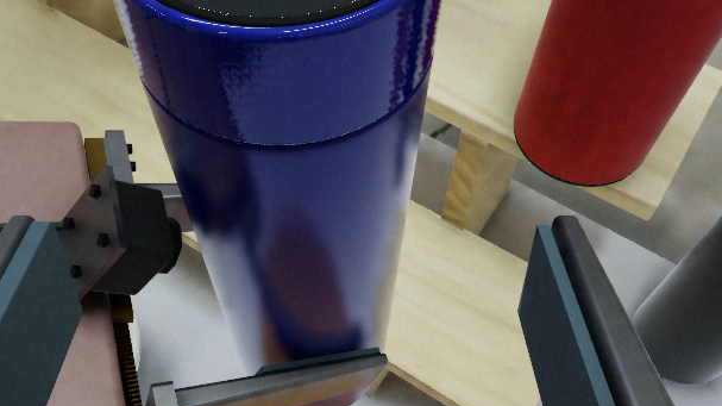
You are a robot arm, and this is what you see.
<question>Is point (186, 368) on the gripper's right or left side? Format: JSON</question>
<answer>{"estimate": "left"}</answer>
<question>If you want to line up with point (657, 267), is it a left or a right move? Format: JSON</question>
<answer>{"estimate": "right"}</answer>
<question>Point (322, 141) sideways from the fingers: how far, in cm? Format: JSON Count right as positive.</question>
<answer>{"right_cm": 0.4}</answer>
<question>How deep is point (186, 368) relative to the fingertips, in the gripper's pointing direction, in cm? Format: JSON</question>
<answer>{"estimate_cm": 21.1}</answer>
<question>Say the depth of point (322, 141). [cm] Format: JSON</question>
<answer>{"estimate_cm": 13.3}</answer>
